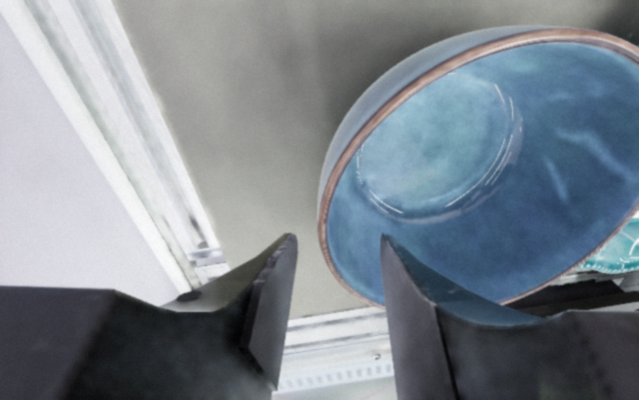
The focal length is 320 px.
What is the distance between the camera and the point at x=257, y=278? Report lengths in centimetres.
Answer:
Roughly 9.0 centimetres from the viewpoint.
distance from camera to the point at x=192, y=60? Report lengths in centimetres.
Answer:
Looks like 15.1 centimetres.
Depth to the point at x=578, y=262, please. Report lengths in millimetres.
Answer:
Roughly 157 millimetres from the viewpoint.
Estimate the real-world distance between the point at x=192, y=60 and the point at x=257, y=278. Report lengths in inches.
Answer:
~4.6 inches
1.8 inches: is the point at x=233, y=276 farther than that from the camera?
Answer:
Yes.
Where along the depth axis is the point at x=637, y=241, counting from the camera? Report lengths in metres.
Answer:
It's 0.232 metres away.
